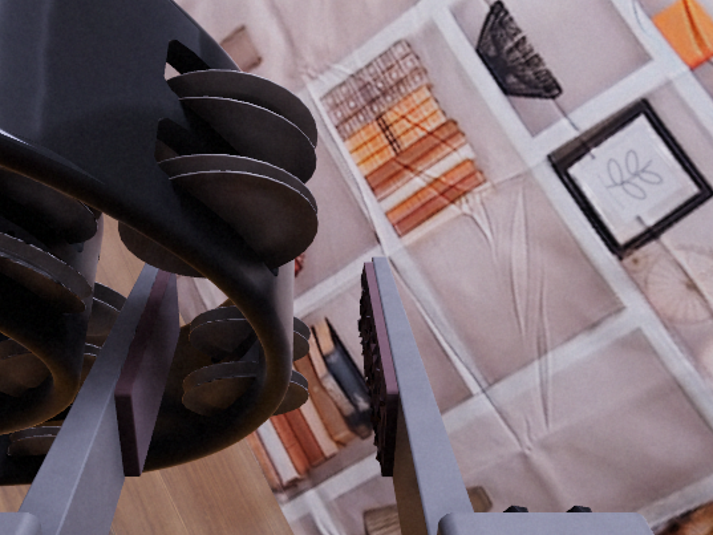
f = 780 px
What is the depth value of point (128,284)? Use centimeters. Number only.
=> 78.0
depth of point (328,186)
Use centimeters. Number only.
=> 81.2
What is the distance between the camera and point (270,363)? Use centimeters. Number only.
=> 17.0
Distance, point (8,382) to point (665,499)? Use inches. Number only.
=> 24.7
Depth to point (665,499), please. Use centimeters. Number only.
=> 69.0
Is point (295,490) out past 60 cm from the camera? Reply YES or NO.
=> YES
